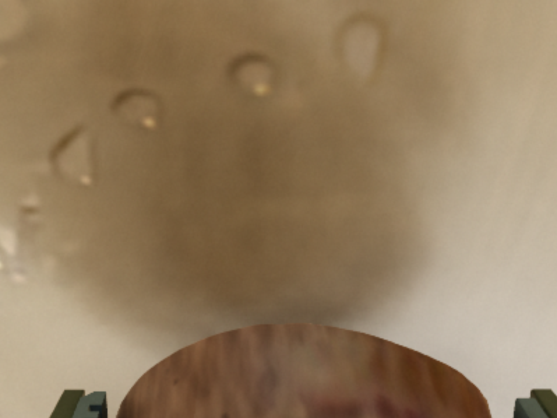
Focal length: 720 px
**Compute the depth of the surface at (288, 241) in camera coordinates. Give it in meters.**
Approximately 0.136 meters.

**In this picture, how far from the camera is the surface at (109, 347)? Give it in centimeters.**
Approximately 15.2 centimeters.

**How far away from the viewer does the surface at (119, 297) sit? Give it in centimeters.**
Approximately 14.4 centimeters.

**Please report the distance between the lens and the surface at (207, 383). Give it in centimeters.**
Approximately 11.2 centimeters.

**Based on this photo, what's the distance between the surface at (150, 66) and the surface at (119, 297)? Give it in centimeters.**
Approximately 5.1 centimeters.

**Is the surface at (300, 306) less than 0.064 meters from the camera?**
No.

